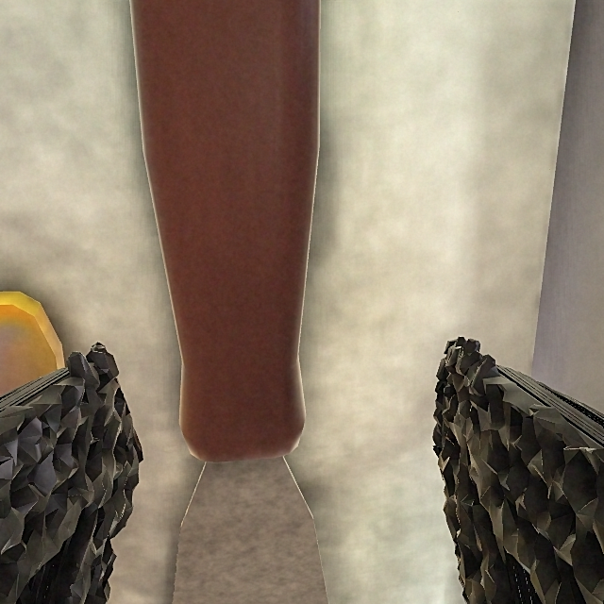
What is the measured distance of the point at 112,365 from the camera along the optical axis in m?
0.07

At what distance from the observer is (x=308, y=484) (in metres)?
0.14

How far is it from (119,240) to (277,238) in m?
0.03

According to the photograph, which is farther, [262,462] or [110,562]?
[262,462]

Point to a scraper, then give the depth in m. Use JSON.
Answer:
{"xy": [241, 226], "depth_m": 0.090}

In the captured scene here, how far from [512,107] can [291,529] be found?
88 millimetres

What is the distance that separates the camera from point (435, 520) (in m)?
0.14

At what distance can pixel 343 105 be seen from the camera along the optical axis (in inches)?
3.87

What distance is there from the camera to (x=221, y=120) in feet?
0.27

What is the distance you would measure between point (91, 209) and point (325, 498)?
76 mm

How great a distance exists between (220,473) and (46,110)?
6.8 cm

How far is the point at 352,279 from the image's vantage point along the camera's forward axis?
0.371 ft

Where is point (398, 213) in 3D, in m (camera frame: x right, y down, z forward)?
(0.016, -0.014, 0.108)

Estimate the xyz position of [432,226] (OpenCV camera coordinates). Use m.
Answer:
(0.022, -0.013, 0.110)

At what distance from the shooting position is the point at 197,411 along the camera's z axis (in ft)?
0.35

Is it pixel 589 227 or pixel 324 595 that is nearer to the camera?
pixel 589 227

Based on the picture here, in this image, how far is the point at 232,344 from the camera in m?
0.10

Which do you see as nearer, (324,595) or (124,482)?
(124,482)
